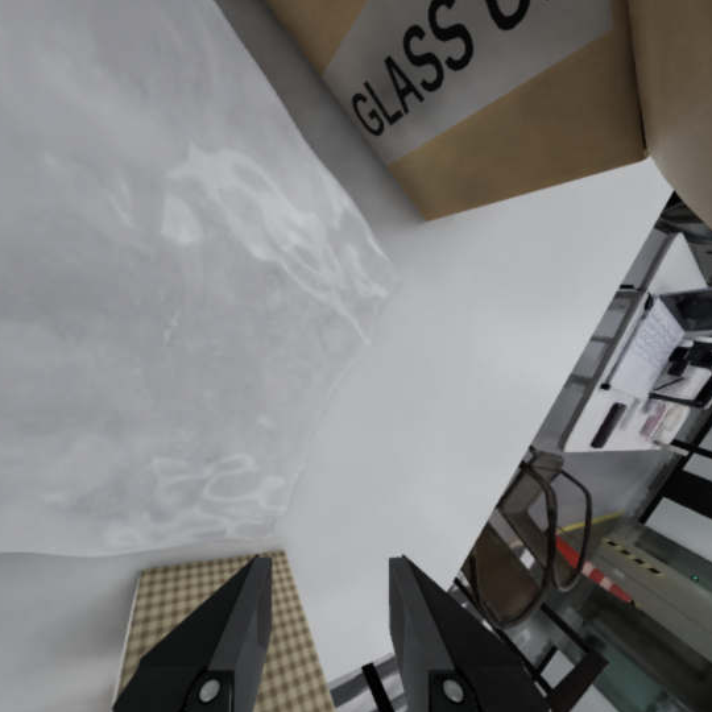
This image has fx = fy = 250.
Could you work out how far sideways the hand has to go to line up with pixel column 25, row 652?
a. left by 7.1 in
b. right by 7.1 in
a
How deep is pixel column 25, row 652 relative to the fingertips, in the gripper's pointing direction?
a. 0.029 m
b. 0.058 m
b
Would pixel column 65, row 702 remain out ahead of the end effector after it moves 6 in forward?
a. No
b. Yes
a
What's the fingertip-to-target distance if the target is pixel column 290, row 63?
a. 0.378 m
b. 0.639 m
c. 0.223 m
c
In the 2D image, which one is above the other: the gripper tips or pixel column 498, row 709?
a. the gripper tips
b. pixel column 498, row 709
a
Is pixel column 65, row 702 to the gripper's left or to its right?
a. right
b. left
b
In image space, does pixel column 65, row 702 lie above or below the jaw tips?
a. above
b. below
b
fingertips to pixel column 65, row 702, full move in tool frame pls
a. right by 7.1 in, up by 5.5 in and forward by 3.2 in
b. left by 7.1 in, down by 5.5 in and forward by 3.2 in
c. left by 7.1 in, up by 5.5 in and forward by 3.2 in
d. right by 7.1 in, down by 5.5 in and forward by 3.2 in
b
